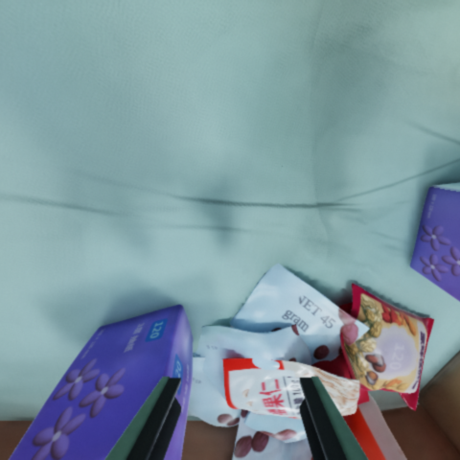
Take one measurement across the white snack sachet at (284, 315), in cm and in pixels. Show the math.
True span ≈ 14.9 cm
Edges: (251, 292), (339, 354)
Span in pixels = √((339 − 251)² + (354 − 292)²) = 108 px
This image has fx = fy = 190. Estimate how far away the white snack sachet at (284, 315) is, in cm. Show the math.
Distance from the camera = focal length × true span ÷ span in pixels = 190 × 14.9 ÷ 108 = 26.2 cm
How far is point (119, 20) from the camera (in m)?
0.13
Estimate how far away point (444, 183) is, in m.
0.23
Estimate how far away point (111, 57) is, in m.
0.14
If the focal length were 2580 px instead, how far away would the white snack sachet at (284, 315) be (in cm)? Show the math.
Distance from the camera = focal length × true span ÷ span in pixels = 2580 × 14.9 ÷ 108 = 355.9 cm
